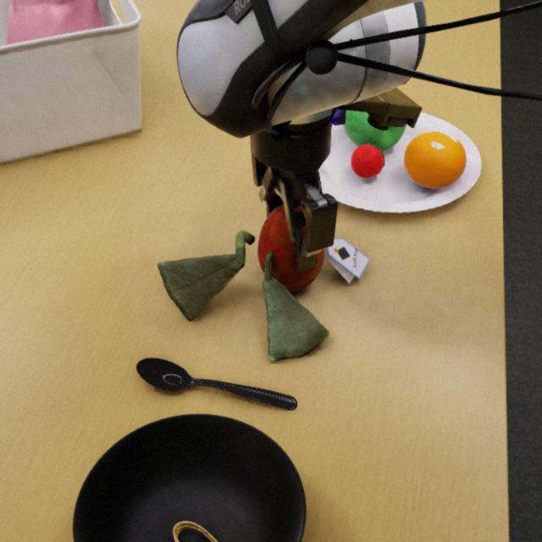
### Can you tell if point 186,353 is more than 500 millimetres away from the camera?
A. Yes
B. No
A. Yes

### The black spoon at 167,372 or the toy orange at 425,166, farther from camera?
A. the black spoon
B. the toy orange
B. the toy orange

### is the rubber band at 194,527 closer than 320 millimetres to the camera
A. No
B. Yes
A. No

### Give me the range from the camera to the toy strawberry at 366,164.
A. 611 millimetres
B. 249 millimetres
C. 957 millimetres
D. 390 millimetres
C. 957 millimetres

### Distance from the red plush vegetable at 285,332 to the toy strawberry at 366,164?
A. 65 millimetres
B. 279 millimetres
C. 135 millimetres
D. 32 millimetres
B. 279 millimetres

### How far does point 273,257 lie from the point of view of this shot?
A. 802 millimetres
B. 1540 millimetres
A. 802 millimetres

